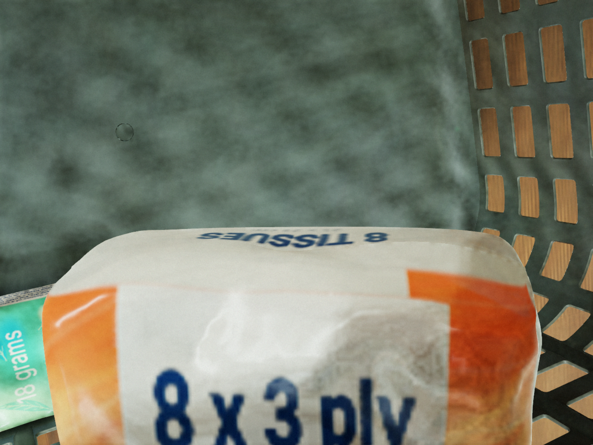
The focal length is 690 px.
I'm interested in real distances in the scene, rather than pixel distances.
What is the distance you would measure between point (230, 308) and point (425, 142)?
0.315 metres

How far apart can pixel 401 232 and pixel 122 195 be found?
0.247 meters

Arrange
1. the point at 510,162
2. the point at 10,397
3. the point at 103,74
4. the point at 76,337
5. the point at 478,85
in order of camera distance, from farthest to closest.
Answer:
the point at 478,85, the point at 510,162, the point at 103,74, the point at 10,397, the point at 76,337

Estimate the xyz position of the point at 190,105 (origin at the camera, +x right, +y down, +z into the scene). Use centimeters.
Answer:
(-4.9, -5.4, 31.9)

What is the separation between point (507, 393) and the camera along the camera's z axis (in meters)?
0.069

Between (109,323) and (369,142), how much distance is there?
0.300m

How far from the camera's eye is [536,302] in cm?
45.7

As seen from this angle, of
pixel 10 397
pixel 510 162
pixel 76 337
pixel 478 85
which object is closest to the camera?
pixel 76 337

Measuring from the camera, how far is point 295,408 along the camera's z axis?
0.071 m

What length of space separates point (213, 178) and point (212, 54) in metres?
0.058

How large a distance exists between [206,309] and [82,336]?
0.013 meters

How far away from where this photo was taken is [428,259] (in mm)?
75

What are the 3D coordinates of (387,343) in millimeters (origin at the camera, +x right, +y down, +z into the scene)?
(9, 12, 69)

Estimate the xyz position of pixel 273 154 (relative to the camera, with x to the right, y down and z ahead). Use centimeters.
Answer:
(-1.1, -3.4, 33.8)

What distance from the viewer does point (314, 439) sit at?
7.2 centimetres

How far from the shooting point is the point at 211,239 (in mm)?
79

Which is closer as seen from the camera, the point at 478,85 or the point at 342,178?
the point at 342,178

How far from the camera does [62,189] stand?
30.1 centimetres

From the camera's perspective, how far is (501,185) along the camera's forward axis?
0.433 metres

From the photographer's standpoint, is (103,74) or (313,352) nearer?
(313,352)

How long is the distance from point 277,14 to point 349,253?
275 millimetres

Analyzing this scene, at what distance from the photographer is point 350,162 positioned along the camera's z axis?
1.169 ft

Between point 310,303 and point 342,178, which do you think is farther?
point 342,178
